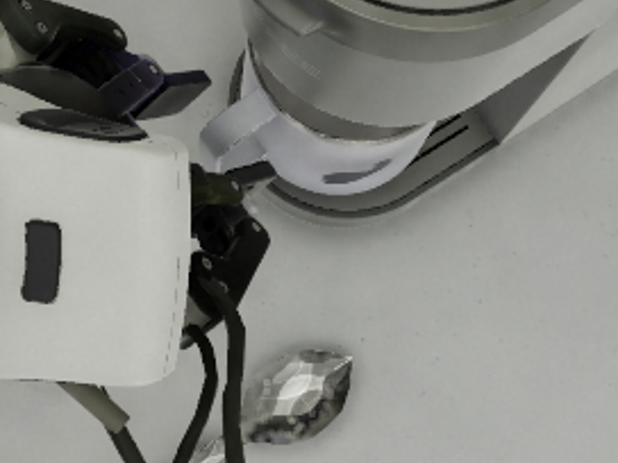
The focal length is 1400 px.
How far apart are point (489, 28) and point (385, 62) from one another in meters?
0.04

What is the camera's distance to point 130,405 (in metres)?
0.65

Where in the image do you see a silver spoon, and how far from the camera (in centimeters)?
[294,393], 64.9 centimeters

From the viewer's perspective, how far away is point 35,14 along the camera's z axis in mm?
480

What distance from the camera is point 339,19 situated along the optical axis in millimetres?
372

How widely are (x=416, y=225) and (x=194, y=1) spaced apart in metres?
0.15

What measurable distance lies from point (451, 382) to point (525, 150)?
117 millimetres

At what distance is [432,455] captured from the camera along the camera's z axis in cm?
65.0

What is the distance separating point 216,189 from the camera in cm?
50.2

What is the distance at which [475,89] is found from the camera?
0.45 metres

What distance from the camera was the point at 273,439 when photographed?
0.64 m

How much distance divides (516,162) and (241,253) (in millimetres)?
229

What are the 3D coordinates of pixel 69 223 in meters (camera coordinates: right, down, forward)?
(-0.060, -0.002, 0.349)

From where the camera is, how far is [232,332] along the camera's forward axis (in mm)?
437

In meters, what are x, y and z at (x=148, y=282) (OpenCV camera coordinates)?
(-0.040, 0.013, 0.350)
